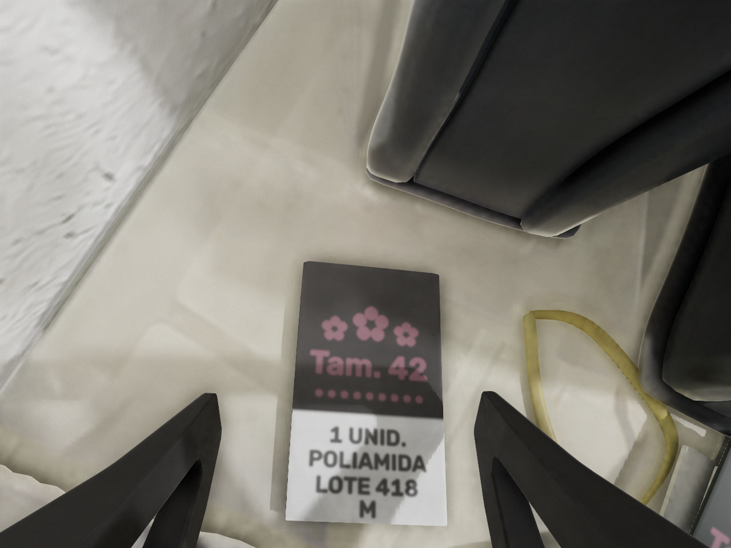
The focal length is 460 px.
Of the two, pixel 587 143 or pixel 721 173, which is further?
pixel 721 173

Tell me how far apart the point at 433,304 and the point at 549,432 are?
46 mm

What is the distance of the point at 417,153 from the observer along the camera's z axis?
0.363 ft

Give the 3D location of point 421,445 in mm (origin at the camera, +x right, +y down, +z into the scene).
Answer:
(15, 45, 121)

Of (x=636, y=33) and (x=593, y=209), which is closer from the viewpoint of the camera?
(x=636, y=33)

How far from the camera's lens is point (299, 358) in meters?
0.123

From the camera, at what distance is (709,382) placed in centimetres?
10.7

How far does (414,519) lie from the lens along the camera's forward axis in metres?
0.118

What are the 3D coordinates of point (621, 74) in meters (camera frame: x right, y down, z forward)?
(0.039, -0.031, 0.070)

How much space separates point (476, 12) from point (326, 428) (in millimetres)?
99

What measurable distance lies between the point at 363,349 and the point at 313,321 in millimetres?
16

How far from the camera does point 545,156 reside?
98 mm

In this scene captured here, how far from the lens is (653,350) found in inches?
4.92

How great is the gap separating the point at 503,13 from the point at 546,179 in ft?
0.149

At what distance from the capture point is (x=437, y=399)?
0.123 meters

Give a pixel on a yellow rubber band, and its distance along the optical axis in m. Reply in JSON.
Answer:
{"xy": [672, 435], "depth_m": 0.125}

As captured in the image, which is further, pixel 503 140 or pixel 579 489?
pixel 503 140

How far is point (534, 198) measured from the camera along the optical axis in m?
0.116
